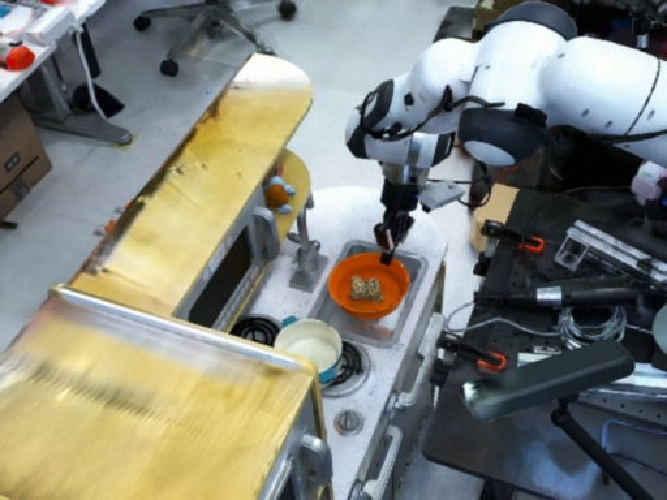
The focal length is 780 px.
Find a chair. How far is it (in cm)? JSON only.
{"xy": [188, 35], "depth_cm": 315.2}
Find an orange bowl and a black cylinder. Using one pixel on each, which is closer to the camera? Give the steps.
Orange bowl: at (338, 288), depth ≈ 156.0 cm
Black cylinder: at (603, 291), depth ≈ 122.4 cm
Depths: 122.4 < 156.0
Answer: black cylinder
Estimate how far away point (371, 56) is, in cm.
316.5
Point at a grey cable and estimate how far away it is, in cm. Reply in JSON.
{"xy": [622, 319], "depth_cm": 122.2}
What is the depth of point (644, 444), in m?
1.112
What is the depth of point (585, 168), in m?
2.115
